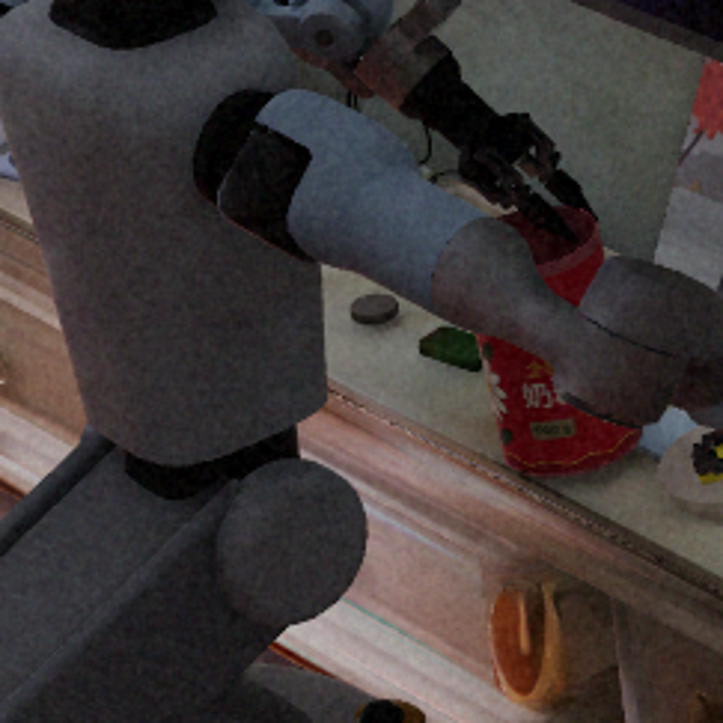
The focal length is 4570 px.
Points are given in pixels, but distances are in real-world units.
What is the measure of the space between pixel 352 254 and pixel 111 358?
1.110ft

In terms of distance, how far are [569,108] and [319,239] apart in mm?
1093

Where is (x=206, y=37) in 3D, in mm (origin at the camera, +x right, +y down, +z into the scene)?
(-124, -260, 3672)

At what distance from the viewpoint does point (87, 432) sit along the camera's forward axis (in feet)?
13.085

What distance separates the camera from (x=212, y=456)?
150.25 inches

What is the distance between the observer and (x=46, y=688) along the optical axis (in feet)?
12.376

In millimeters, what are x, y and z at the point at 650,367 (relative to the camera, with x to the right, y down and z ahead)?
(212, 4, 3364)

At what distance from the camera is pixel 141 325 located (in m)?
3.745

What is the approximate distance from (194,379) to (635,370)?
0.533 meters

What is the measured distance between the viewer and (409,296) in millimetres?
3504

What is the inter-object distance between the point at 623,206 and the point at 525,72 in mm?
176

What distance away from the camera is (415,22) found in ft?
13.431

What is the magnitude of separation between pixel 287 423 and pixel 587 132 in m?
0.841

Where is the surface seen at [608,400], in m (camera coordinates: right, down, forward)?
(0.182, 0.028, 3.368)

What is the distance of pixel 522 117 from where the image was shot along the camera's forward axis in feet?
13.607

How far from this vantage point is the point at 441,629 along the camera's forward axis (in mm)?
4460

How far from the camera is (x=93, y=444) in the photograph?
155.76 inches

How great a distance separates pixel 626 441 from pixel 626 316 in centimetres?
77.9
